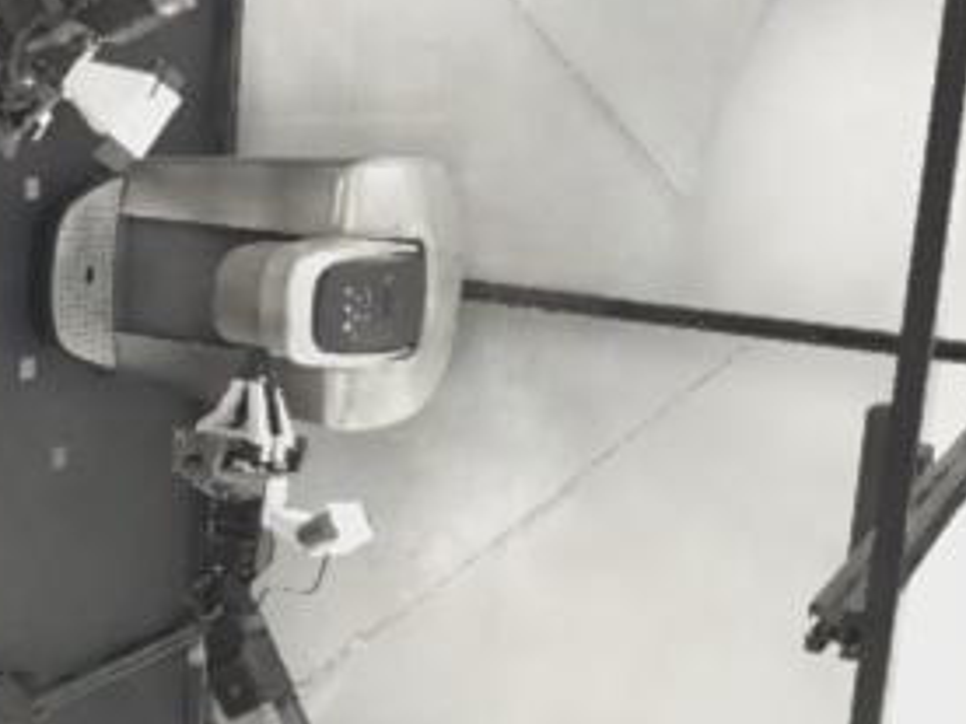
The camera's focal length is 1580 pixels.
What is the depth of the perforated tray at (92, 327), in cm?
151.2
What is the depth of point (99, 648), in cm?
167.4
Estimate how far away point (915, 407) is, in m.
0.581
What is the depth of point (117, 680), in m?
1.711
